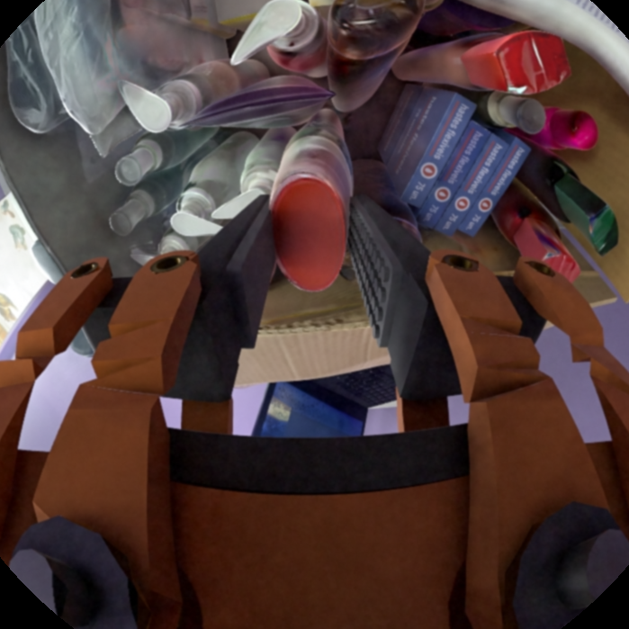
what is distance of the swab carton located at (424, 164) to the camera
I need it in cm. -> The swab carton located at (424, 164) sits about 14.6 cm away.
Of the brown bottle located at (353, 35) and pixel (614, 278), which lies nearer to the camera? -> Pretty sure it's the brown bottle located at (353, 35).
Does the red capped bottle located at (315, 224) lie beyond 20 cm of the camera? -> No
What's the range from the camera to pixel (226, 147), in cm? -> Its depth is about 20.1 cm.
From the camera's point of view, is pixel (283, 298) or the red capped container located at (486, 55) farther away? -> Pixel (283, 298) is the more distant one.
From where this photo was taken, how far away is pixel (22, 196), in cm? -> Its depth is about 8.4 cm.
